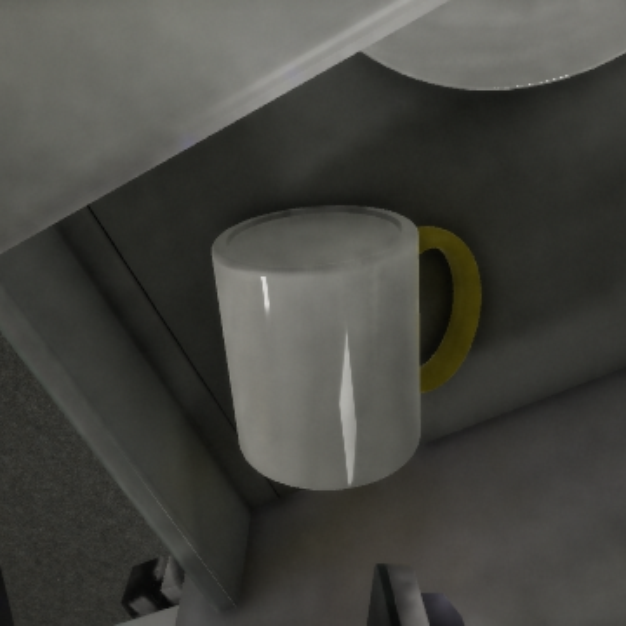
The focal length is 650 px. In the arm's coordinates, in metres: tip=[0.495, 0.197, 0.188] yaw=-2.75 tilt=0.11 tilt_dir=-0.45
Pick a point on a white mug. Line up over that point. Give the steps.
White mug: pixel (317, 399)
Where the gripper would land: (243, 303)
Error right in the image: about 0.028 m
Error up in the image: about -0.033 m
Image right, in the arm's axes = (cos(yaw), sin(yaw)) = (cos(-2.75), sin(-2.75)) = (-0.924, -0.382)
Image up, in the arm's axes = (-sin(yaw), cos(yaw)) = (0.382, -0.924)
Move = error right * image right + error up * image up = 0.028 * (-0.924, -0.382) + (-0.033) * (0.382, -0.924) = (-0.038, 0.020) m
Target = tip + move = (0.495, 0.197) + (-0.038, 0.020) = (0.457, 0.217) m
Distance to move = sqrt((-0.038)^2 + 0.020^2) = 0.043 m
Lined up already (within 0.02 m)? 0.043 >= 0.02, so no
